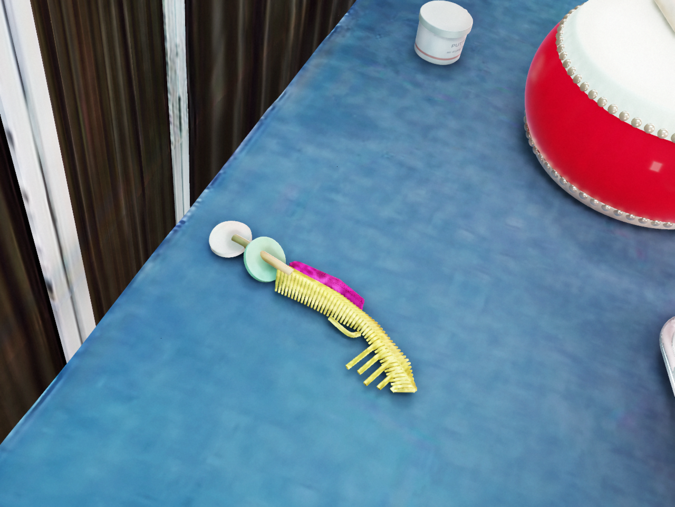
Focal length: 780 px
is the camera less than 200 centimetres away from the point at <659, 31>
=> yep
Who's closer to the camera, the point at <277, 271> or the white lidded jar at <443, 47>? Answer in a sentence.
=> Weighing the point at <277, 271> against the white lidded jar at <443, 47> for camera distance, the nearer is the point at <277, 271>.
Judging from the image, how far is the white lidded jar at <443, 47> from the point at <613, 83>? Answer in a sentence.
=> Between the white lidded jar at <443, 47> and the point at <613, 83>, the distance is 23.0 centimetres.
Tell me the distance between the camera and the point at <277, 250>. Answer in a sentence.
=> The estimated depth of the point at <277, 250> from the camera is 62.7 centimetres.
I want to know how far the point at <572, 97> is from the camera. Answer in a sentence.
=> The point at <572, 97> has a depth from the camera of 66.9 centimetres.
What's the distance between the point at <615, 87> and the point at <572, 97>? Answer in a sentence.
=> The direct distance between the point at <615, 87> and the point at <572, 97> works out to 3.8 centimetres.
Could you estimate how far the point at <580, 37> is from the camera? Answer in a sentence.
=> In this image, the depth of the point at <580, 37> is roughly 68.3 centimetres.
